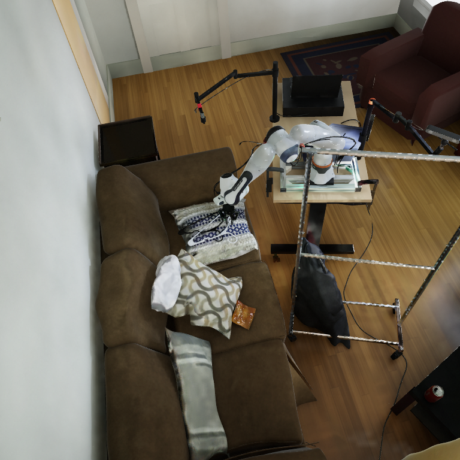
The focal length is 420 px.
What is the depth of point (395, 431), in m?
2.53
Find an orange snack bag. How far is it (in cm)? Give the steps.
Pixel: (245, 314)
Opposite edges: (239, 325), (246, 305)
Size in the image = √((246 − 239)² + (325 − 305)²) = 21 px
Real size ≈ 13.0 cm
Depth = focal length × real size / size in the image = 420 × 13.0 / 21 = 260.0 cm
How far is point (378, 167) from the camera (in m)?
3.76
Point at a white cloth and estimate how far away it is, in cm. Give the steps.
Pixel: (165, 287)
Opposite edges: (161, 311), (173, 255)
Size in the image = √((173 − 161)² + (311 − 255)²) = 57 px
Real size ≈ 32.9 cm
Depth = focal length × real size / size in the image = 420 × 32.9 / 57 = 242.4 cm
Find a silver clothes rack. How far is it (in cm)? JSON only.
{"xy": [394, 308], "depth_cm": 291.2}
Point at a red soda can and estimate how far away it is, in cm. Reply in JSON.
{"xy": [433, 396], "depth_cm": 211.0}
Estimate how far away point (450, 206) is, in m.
3.45
